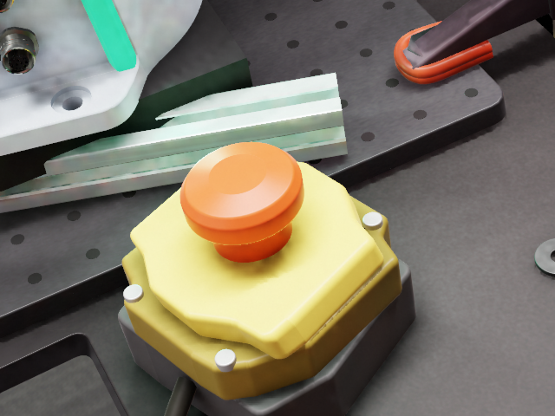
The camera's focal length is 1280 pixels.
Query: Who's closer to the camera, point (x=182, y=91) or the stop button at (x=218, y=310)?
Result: the stop button at (x=218, y=310)
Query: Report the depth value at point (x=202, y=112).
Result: 21.3 inches
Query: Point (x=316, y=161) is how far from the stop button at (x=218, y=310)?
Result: 5.1 inches
